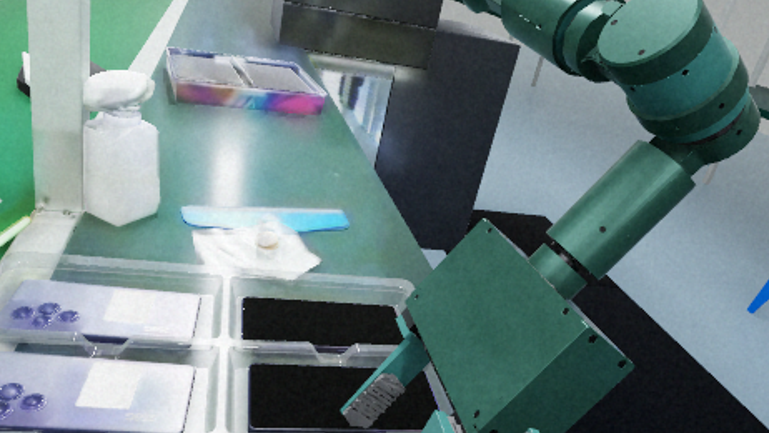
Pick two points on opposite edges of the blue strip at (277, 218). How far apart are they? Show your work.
Real span ~ 22.7 cm
Endpoints: (181, 217), (347, 219)
Span in pixels = sqrt((347 - 181)**2 + (219 - 217)**2) = 166 px
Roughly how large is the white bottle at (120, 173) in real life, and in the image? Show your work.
Real span ~ 13.7 cm
Endpoints: (119, 108), (122, 224)
Span in pixels = sqrt((122 - 119)**2 + (224 - 108)**2) = 116 px
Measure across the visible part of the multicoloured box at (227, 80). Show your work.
Real span ~ 33.7 cm
Endpoints: (168, 73), (326, 93)
Span in pixels = sqrt((326 - 168)**2 + (93 - 73)**2) = 159 px
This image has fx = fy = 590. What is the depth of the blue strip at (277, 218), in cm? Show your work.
Depth = focal length * real span / span in pixels = 590 * 22.7 / 166 = 80.7 cm
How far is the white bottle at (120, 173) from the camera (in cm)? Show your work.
Depth = focal length * real span / span in pixels = 590 * 13.7 / 116 = 69.7 cm
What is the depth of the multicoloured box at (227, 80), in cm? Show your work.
Depth = focal length * real span / span in pixels = 590 * 33.7 / 159 = 125.1 cm
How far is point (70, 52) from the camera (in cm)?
63.4
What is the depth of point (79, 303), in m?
0.548
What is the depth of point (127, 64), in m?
1.433
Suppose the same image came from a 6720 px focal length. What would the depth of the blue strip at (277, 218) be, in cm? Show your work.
Depth = focal length * real span / span in pixels = 6720 * 22.7 / 166 = 918.9 cm
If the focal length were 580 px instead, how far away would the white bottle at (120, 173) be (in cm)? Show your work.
Depth = focal length * real span / span in pixels = 580 * 13.7 / 116 = 68.5 cm
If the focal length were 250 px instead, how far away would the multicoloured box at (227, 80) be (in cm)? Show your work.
Depth = focal length * real span / span in pixels = 250 * 33.7 / 159 = 53.0 cm
